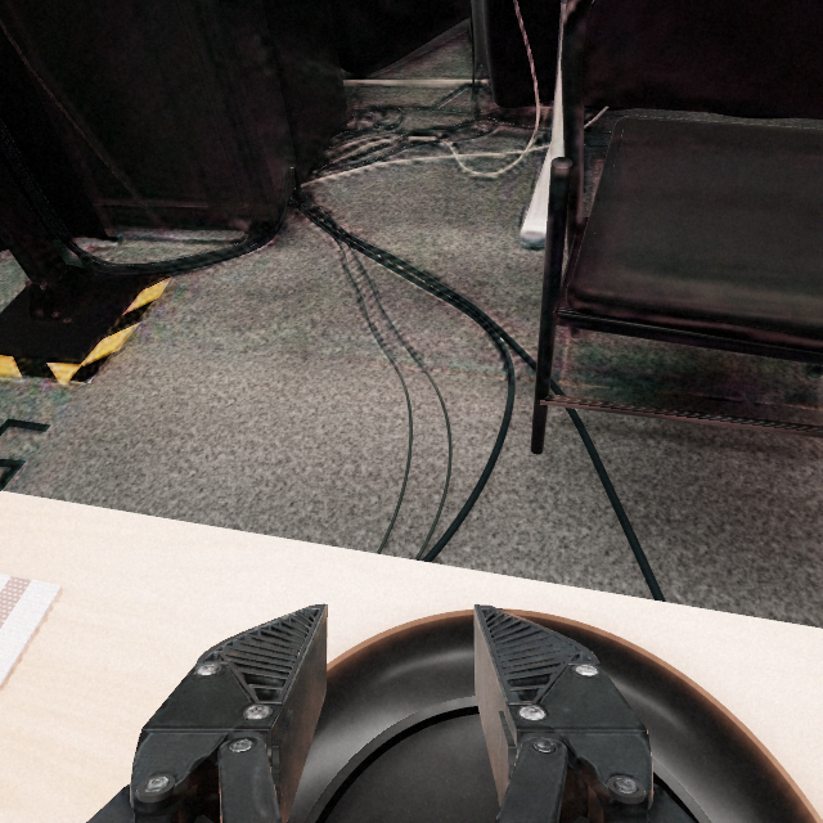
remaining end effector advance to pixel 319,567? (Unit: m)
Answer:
The approach-axis offset between the TCP and pixel 319,567 is 0.08 m.
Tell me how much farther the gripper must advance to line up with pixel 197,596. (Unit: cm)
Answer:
Counting only the direction the gripper points, pixel 197,596 is ahead of the jaw tips by 8 cm.
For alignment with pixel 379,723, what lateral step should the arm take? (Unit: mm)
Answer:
The left-right offset of pixel 379,723 with respect to the end effector is 13 mm to the left.
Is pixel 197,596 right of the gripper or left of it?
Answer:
To reach pixel 197,596, the hand has to go left.
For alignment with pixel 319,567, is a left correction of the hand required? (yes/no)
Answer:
Yes
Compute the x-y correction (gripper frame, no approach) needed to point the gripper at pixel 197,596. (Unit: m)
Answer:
To line the gripper up with pixel 197,596 in its own frame, it should move 0.09 m to the left and 0.01 m down.
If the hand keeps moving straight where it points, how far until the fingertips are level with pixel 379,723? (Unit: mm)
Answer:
The gripper's remaining advance to be level with pixel 379,723 is 18 mm.
